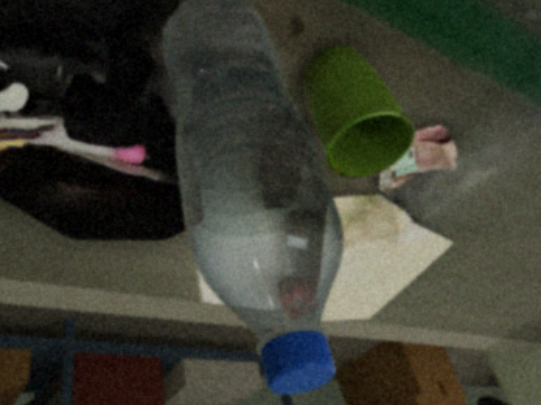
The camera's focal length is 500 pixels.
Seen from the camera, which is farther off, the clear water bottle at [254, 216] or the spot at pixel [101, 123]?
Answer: the spot at pixel [101, 123]
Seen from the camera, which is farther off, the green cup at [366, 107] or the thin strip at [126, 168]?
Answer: the thin strip
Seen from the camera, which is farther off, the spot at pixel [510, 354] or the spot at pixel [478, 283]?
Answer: the spot at pixel [510, 354]
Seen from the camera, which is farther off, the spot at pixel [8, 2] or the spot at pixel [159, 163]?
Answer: the spot at pixel [159, 163]
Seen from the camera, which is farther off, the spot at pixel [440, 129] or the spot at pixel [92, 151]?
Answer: the spot at pixel [440, 129]
